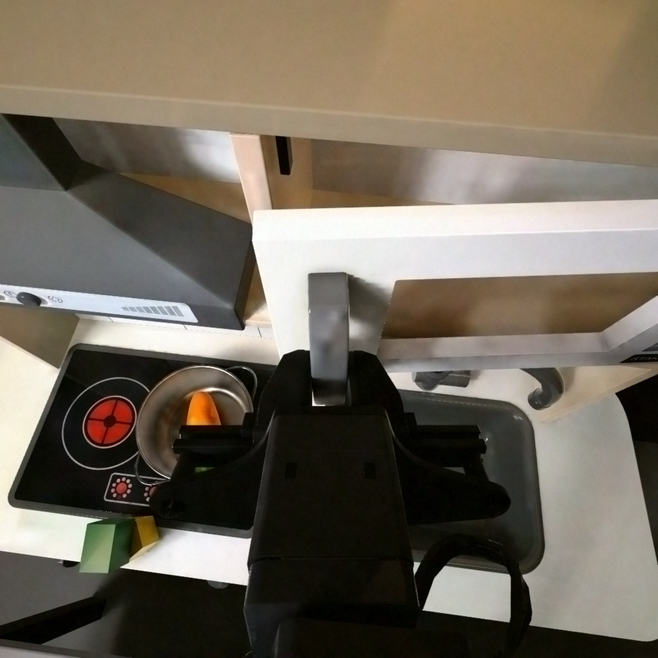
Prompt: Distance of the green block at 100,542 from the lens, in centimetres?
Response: Roughly 35.7 centimetres.

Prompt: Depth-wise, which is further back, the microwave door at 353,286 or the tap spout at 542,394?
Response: The tap spout.

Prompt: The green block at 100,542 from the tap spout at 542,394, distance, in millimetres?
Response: Roughly 429 millimetres.

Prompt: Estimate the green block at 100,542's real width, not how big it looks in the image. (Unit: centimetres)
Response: Roughly 4.4 centimetres.

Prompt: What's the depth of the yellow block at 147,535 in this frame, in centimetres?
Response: Roughly 40.6 centimetres.

